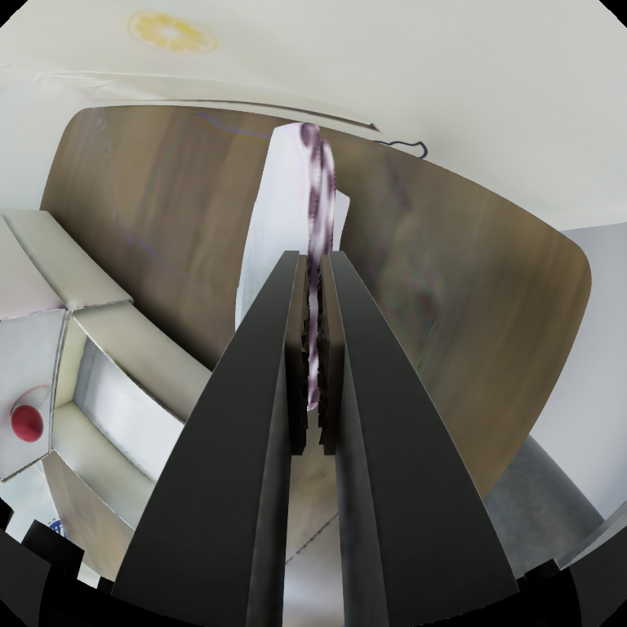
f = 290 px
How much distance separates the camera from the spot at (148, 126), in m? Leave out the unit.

0.206

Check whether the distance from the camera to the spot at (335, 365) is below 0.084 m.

yes

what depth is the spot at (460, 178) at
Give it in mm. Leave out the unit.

180

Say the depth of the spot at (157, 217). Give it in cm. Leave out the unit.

21.6

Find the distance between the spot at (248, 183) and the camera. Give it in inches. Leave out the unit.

8.0

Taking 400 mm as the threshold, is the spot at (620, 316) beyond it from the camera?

yes

